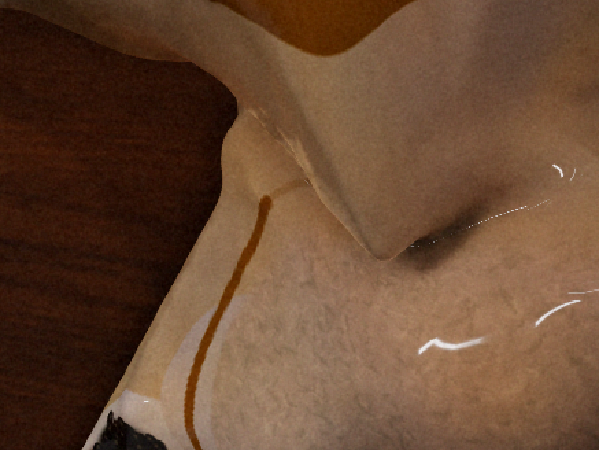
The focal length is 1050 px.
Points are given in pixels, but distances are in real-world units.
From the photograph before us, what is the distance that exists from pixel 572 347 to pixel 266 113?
2.40 inches

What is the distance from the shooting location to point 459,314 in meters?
0.175

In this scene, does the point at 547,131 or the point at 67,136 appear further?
the point at 67,136

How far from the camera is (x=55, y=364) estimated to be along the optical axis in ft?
0.804

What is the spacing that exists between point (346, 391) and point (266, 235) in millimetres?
35

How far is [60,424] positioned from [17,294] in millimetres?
35

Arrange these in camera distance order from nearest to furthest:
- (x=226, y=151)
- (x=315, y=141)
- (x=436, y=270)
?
(x=315, y=141) → (x=436, y=270) → (x=226, y=151)

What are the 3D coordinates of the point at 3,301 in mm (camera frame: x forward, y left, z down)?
(239, 68, 17)

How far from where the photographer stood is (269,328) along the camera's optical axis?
0.659 feet

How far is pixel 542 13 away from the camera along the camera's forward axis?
169 millimetres

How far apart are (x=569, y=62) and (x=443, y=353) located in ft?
0.173

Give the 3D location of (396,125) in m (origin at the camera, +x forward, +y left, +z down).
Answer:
(0.159, -0.015, -0.015)

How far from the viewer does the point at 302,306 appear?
0.640 ft

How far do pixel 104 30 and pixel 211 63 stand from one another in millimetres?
23

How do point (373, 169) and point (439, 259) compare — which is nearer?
point (373, 169)

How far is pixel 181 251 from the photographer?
0.235 m

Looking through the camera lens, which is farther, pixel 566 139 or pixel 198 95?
pixel 198 95

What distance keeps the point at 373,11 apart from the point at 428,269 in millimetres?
50

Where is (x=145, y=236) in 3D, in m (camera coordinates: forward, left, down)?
(0.234, 0.034, 0.003)

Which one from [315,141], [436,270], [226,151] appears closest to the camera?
[315,141]

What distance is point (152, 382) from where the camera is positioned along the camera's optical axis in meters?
0.219

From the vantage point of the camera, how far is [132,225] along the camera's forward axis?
0.233 meters

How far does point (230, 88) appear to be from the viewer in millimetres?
183
